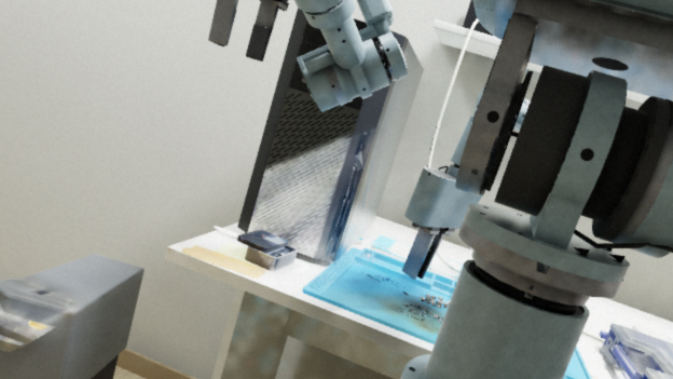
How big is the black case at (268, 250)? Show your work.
True span ≈ 10.4 cm
Edge pixels: (237, 238), (294, 261)
Span in the image = √((294 - 237)² + (261 - 238)²) = 61 px
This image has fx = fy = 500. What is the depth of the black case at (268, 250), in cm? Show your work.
Depth = focal length × true span / span in the image = 500 × 10.4 / 61 = 85.2 cm
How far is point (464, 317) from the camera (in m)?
0.370
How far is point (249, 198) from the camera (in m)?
0.887
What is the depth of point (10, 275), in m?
1.717
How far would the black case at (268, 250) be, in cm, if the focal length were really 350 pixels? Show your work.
Depth = focal length × true span / span in the image = 350 × 10.4 / 61 = 59.7 cm
